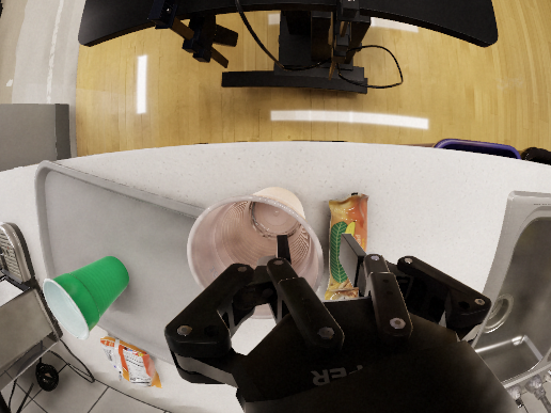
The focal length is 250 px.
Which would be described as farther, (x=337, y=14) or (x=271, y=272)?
(x=337, y=14)

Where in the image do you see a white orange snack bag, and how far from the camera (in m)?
(135, 360), 0.337 m

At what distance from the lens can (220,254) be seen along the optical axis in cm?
20.0

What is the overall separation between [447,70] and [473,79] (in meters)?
0.165

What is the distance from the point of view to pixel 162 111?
1110 mm

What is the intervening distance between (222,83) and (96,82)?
90.1 cm

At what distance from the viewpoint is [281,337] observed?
0.078 meters

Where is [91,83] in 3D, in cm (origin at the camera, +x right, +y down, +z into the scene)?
(-112.9, -75.8, 111.1)

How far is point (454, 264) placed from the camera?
258mm

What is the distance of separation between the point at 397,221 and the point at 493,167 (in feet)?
0.490

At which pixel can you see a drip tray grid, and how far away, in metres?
(14, 265), 0.347 metres

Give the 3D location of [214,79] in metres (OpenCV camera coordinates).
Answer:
(-0.284, -0.595, 1.041)

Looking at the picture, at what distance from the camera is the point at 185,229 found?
28.8 centimetres

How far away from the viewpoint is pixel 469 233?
24.5cm

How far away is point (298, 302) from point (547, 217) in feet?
1.421

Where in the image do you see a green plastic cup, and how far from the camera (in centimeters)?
(67, 290), 20.7 centimeters

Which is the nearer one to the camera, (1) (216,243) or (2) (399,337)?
(2) (399,337)

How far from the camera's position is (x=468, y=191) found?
0.234 m

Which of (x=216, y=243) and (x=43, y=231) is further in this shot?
(x=43, y=231)

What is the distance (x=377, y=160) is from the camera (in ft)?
0.794
